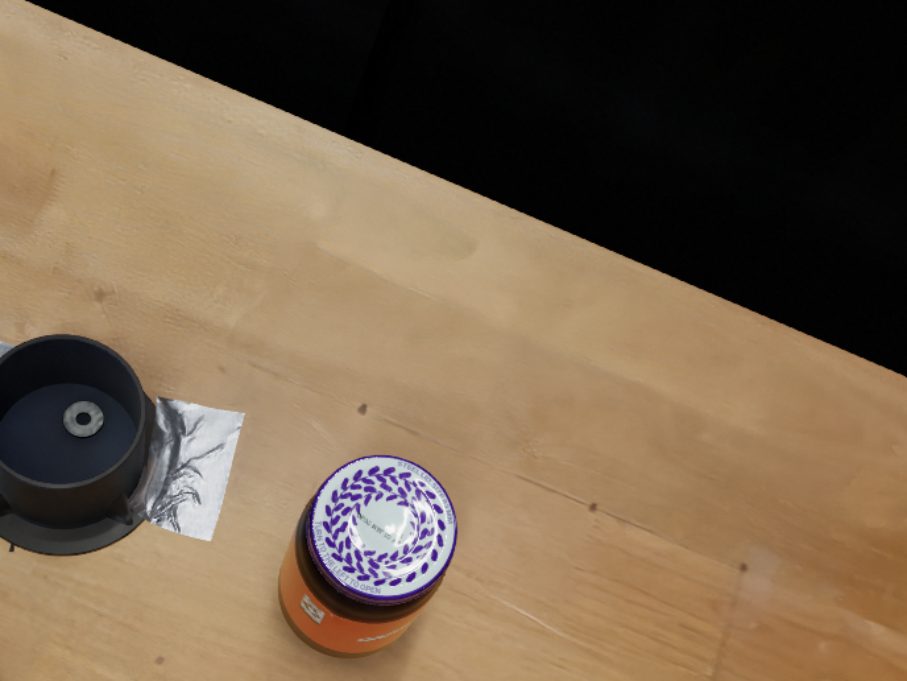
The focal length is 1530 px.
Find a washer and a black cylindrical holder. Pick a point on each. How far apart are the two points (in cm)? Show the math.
Washer: pixel (81, 430), depth ≈ 78.4 cm
Black cylindrical holder: pixel (21, 413), depth ≈ 78.6 cm
Offset across the image ≈ 3.2 cm
Depth offset = 78.6 - 78.4 = 0.2 cm
Total distance = √(offset across the image² + depth offset²) = √(3.2² + 0.2²) = 3.2 cm
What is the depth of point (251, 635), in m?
0.768
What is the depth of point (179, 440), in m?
0.798
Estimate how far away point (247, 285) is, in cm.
83.6
